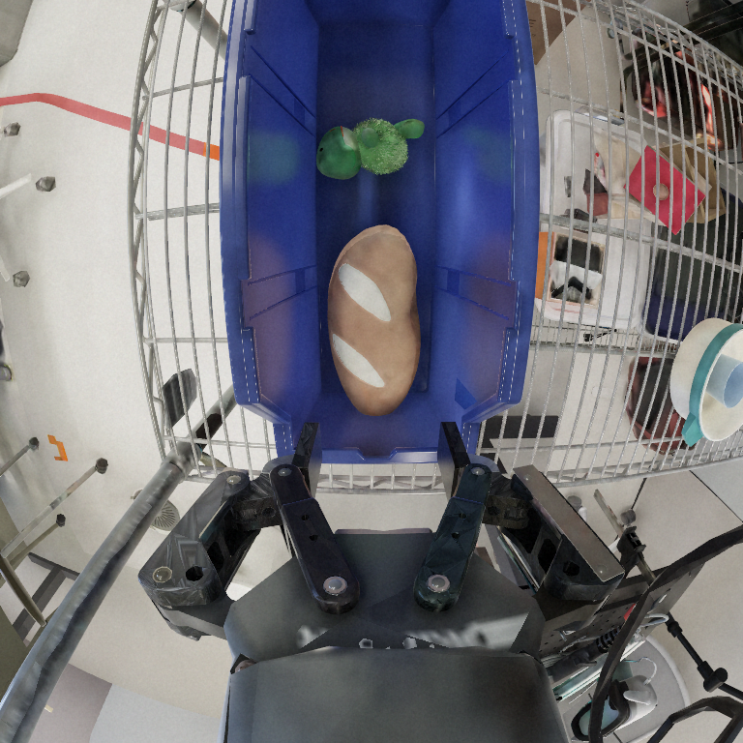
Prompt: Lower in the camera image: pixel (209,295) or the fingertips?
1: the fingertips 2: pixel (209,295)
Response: 1

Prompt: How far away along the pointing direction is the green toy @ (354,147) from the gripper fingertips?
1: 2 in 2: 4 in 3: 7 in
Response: 2

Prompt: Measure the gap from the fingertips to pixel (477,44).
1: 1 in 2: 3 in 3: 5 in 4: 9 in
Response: 4

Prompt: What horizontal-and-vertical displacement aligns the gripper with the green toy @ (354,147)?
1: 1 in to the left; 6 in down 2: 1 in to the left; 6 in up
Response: 2

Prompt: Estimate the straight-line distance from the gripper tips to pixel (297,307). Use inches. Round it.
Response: 4 in.

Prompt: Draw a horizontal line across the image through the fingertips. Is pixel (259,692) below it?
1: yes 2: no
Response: 1

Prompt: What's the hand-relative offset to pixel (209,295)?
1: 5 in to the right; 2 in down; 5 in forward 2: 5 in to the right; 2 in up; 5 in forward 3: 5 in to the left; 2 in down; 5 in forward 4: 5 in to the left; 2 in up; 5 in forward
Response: 4

